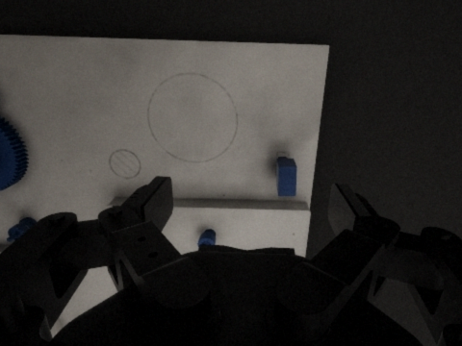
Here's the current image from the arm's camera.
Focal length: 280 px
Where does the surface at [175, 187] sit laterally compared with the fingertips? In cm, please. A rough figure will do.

6 left

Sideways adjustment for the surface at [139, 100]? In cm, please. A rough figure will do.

8 left

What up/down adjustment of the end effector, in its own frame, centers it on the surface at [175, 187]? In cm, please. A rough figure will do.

2 down

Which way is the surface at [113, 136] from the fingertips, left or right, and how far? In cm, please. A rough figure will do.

10 left

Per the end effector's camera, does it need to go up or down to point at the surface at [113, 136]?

up

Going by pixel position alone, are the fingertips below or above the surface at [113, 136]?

below

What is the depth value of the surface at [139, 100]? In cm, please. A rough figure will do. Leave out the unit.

19

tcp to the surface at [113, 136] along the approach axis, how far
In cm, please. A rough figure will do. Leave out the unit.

5

